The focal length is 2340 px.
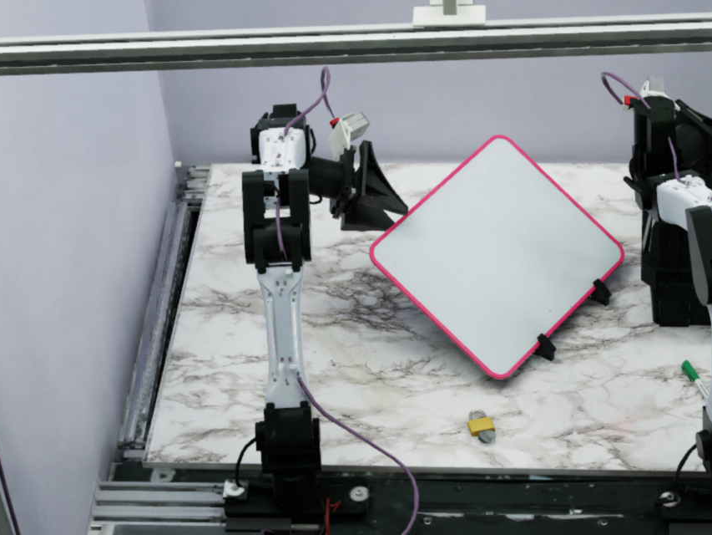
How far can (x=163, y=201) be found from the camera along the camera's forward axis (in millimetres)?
3841

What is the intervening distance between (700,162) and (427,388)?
0.52 meters

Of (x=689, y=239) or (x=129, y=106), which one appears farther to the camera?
(x=129, y=106)

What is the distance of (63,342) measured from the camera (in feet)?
10.49

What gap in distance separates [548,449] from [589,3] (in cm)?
75.2

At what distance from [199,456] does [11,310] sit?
51.3 cm

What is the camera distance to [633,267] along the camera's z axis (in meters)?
3.64

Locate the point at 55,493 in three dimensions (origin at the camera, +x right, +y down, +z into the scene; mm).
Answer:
(-401, 301, 3124)

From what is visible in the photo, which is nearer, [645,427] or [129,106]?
[645,427]

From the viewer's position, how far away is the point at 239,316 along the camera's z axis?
3609 mm

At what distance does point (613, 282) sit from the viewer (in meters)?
3.61

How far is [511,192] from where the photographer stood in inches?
141.49

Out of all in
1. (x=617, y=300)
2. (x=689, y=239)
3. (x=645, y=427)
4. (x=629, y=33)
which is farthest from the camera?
(x=617, y=300)

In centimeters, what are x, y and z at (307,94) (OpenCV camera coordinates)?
(-7.9, -28.3, 382.2)

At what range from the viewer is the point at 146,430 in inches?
136.05

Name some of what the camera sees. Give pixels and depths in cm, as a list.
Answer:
- whiteboard (508, 221): 356.5 cm

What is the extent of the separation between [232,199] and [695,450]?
0.93m

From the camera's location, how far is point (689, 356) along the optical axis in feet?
11.39
